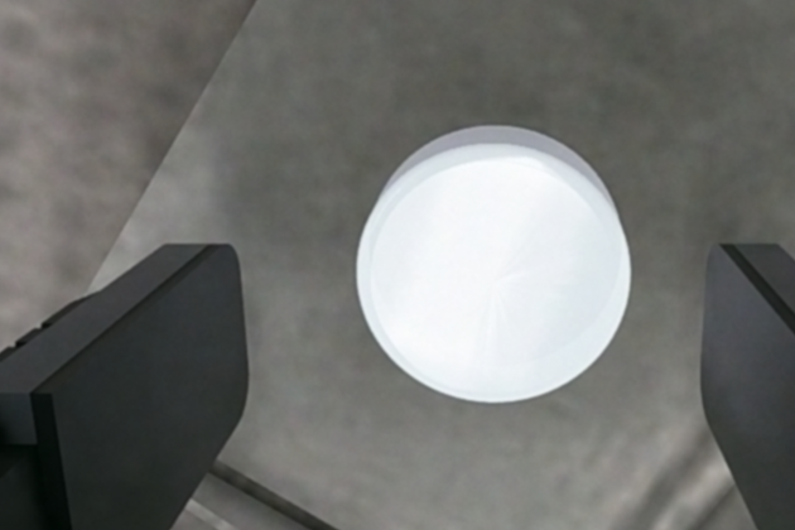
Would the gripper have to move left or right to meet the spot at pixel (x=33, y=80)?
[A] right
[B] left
B

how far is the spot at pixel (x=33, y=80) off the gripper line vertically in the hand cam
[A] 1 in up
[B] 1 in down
A

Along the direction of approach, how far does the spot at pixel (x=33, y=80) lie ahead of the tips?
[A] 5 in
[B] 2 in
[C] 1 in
C

